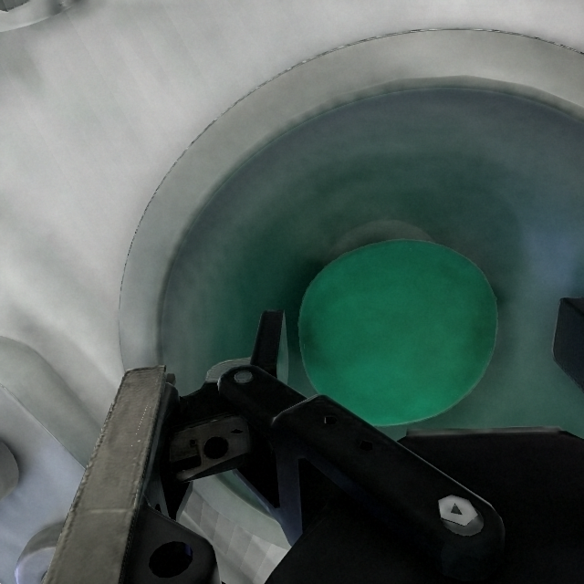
(1) Find the distance between the point at (382,7) and the camera. [cm] Round it. Just the number.
Solution: 10
(2) Is it the case that the point at (564,296) lies farther from the camera than the green ball @ (374,359)? Answer yes or no.
Solution: yes
(3) What's the distance to the point at (140,546) from the camera position (cm)? Round it. Just the number.
Solution: 7
(4) Say the depth of the point at (369,445). [cm] Round it. Just the number.
Solution: 8
(5) What's the camera's distance to the point at (328,76) (cm)? Round it. Just the number.
Solution: 11
(6) What's the z-distance of the point at (408,553) from the camera (cm)? Round it. Just the number.
Solution: 7
(7) Along the viewing direction, how far away is the point at (322,413) (cm)? Round it. Just the number.
Solution: 9
(8) How far apart are the green ball @ (374,359) and the point at (322,413) in real space, point to point (cm)? Round it. Just the number.
Solution: 5
